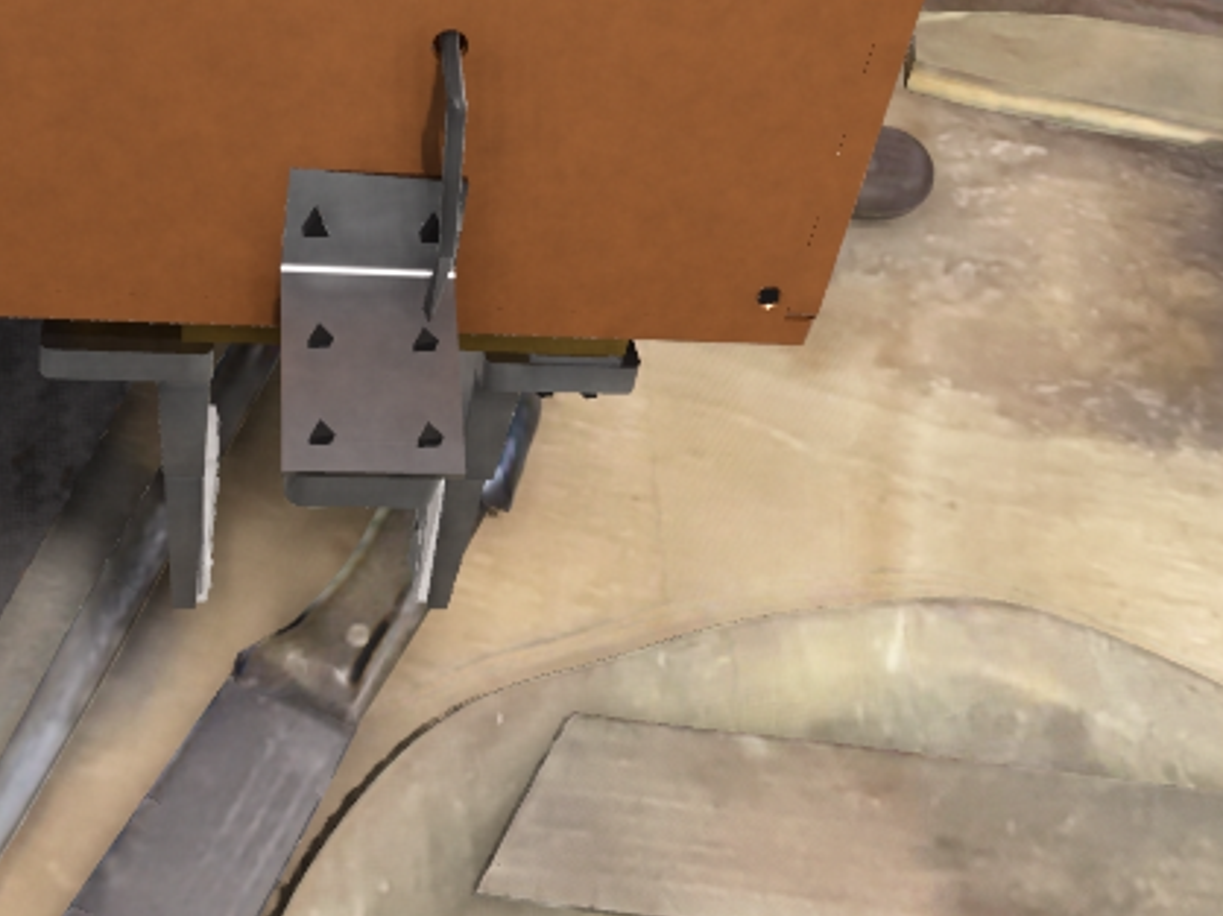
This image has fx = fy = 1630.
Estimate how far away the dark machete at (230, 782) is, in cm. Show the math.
Real span ≈ 4.7 cm
Endpoints: (179, 748), (304, 833)
Span in pixels = sqrt((304 - 179)^2 + (833 - 748)^2) = 151 px
Distance = focal length * real span / span in pixels = 1630 * 4.7 / 151 = 50.7 cm
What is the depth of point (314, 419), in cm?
24.1
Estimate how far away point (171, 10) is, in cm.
22.6
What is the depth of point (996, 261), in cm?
65.3
